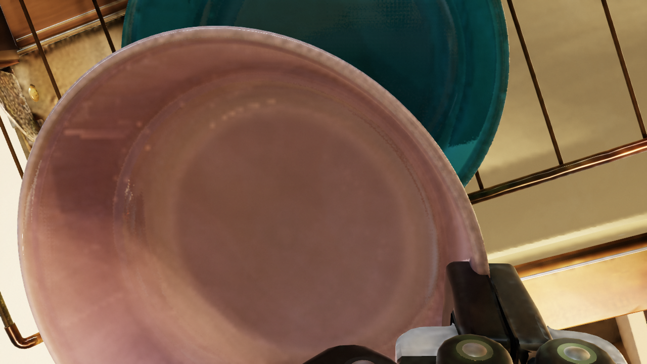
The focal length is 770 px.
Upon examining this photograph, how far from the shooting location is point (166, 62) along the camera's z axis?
0.579 ft

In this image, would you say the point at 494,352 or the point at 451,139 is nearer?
the point at 494,352

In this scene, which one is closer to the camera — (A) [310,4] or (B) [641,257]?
(A) [310,4]

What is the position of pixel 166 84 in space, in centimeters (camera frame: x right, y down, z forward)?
(-3.9, -2.4, 19.2)

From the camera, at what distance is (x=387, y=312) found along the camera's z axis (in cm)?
20.4

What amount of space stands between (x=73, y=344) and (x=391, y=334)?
83mm

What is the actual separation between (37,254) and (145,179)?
0.115 feet

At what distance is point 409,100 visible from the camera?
25.6 cm

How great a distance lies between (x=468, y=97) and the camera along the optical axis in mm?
242

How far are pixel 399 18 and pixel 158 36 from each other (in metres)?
0.108

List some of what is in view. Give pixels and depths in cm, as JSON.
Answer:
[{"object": "oven wire rack", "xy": [592, 161], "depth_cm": 24.9}]

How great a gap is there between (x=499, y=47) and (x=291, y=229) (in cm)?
7.6

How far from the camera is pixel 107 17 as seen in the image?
354 mm

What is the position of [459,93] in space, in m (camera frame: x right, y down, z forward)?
(0.043, -0.028, 0.247)

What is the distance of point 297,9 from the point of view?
10.13 inches

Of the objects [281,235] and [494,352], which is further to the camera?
[281,235]

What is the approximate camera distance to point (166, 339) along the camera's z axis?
21.9cm

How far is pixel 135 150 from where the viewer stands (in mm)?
207
